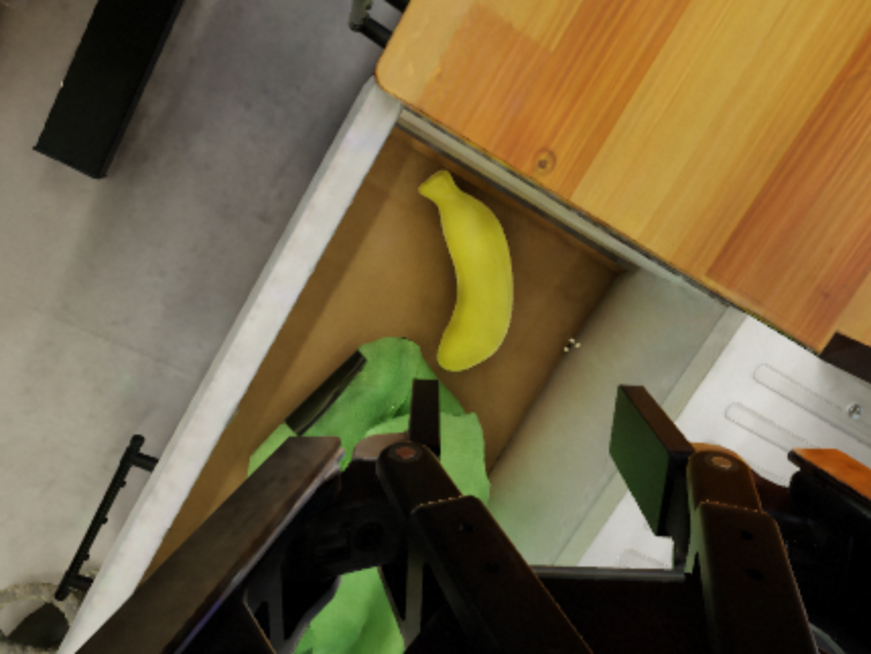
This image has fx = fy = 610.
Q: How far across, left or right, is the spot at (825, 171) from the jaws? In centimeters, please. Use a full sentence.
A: The left/right gap between the gripper fingers and the spot at (825, 171) measures 11.5 centimeters to the right.
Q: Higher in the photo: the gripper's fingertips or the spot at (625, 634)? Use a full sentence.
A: In the photo, the gripper's fingertips appear higher than the spot at (625, 634).
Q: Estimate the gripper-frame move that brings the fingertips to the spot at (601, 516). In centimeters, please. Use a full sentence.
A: The hand-frame displacement from the fingertips to the spot at (601, 516) is 4.3 centimeters to the right, 7.6 centimeters down and 5.5 centimeters forward.
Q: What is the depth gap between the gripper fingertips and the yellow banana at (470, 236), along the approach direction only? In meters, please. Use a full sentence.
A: Looking down the gripper's axis, the fingertips are behind the yellow banana at (470, 236) by 0.102 meters.
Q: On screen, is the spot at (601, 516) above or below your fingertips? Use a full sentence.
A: The spot at (601, 516) appears below the fingertips in the picture.
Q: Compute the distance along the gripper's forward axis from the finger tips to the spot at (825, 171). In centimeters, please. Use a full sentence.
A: Looking down the gripper's axis, the fingertips are behind the spot at (825, 171) by 6.2 centimeters.
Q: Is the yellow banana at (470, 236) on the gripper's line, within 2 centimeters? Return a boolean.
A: False
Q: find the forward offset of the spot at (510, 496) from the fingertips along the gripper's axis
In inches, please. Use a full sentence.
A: To be level with the spot at (510, 496), the gripper must still advance 4.7 inches.
